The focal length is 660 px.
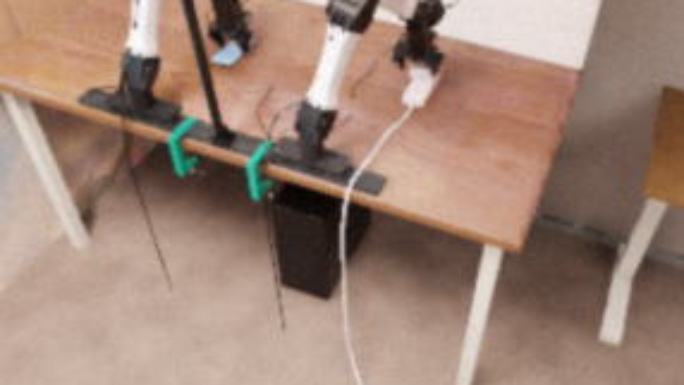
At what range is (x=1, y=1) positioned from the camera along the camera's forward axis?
6.789 ft

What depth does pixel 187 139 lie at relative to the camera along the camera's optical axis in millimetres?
1814

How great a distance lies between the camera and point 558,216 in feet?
8.349

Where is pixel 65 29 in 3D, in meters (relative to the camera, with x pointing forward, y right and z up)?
(2.216, -0.852, 0.508)

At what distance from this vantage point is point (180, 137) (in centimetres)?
179.0

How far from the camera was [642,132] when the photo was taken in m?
2.148

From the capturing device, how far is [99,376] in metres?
2.174

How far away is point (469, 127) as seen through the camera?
1838 mm

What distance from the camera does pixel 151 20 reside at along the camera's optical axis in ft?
5.696

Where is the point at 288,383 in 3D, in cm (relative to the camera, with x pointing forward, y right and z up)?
(212.5, -16.1, -61.8)

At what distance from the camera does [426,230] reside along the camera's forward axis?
8.508 ft

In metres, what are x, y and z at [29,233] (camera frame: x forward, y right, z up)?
(2.477, -1.084, -0.150)
